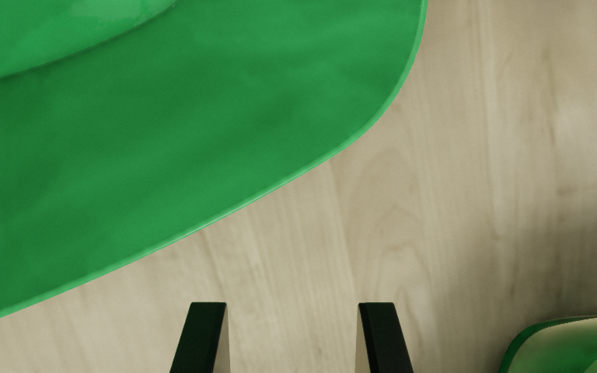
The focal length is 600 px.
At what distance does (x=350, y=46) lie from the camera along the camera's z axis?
0.191 metres

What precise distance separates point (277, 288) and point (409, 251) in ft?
0.234

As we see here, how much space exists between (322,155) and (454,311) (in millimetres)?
191

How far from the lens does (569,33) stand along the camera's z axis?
0.298 metres

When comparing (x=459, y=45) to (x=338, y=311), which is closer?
(x=459, y=45)

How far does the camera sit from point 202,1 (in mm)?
219

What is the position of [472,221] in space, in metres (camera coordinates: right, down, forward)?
(0.091, 0.018, 0.314)

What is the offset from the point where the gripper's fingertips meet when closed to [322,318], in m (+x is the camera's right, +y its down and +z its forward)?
(0.013, 0.034, 0.182)

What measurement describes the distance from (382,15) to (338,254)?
0.450 ft

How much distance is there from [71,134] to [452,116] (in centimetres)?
17.5

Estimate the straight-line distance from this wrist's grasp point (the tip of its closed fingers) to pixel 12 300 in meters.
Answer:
0.084

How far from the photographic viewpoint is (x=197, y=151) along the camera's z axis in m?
0.189

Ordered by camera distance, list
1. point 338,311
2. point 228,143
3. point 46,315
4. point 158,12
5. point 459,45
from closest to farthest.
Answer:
point 228,143, point 158,12, point 46,315, point 459,45, point 338,311

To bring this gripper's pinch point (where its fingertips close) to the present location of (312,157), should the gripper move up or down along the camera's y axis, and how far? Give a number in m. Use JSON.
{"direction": "up", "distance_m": 0.040}

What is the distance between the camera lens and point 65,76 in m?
0.210

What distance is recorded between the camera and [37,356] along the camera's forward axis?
0.250m

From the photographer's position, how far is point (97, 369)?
262mm

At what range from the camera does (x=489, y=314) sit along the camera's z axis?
34.1cm

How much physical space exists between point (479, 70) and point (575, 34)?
0.058 metres

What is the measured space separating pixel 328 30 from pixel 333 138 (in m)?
0.041

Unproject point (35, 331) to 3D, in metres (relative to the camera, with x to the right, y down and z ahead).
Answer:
(-0.108, 0.060, 0.246)

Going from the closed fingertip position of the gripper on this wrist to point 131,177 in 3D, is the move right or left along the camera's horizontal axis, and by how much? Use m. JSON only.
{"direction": "left", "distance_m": 0.051}

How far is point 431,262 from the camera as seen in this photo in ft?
1.026

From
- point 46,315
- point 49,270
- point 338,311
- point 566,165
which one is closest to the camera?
point 49,270

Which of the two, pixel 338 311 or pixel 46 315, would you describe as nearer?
pixel 46 315

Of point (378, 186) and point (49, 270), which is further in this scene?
point (378, 186)

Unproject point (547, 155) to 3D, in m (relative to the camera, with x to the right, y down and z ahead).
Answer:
(0.132, -0.017, 0.319)
